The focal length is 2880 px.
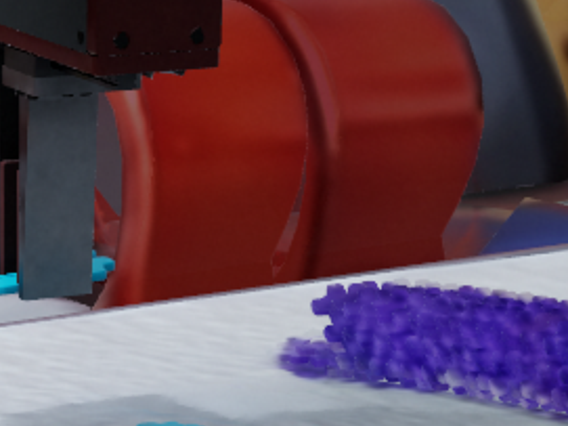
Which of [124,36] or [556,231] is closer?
[124,36]

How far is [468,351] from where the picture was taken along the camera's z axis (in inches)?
41.91

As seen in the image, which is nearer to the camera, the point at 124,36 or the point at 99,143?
the point at 124,36

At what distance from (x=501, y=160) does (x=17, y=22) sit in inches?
60.47

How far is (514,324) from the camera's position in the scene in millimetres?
1059

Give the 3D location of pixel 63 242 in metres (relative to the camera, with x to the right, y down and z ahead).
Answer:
(-0.071, 0.010, 0.938)

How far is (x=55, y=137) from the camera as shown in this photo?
0.926 m

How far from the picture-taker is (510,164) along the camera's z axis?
2418mm

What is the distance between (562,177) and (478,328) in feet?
4.605

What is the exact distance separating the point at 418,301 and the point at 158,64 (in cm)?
26.8

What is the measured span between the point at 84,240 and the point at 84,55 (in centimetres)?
9.9

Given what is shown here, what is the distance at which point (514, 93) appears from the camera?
7.960ft

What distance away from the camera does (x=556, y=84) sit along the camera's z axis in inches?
96.72

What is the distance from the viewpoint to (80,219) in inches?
36.96

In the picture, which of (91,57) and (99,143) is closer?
(91,57)

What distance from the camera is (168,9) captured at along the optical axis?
0.863 meters

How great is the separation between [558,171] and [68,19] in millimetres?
1613

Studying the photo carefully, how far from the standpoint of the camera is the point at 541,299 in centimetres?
109.6

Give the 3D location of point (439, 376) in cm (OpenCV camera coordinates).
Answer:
(5.8, 6.1, 106.9)

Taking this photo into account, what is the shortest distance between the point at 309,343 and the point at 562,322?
0.435 ft

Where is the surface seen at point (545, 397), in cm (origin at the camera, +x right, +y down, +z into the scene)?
(9.4, 6.6, 103.0)

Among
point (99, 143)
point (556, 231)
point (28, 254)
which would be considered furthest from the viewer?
point (99, 143)

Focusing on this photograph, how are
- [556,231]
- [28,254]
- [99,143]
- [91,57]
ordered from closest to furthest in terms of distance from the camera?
[91,57], [28,254], [556,231], [99,143]
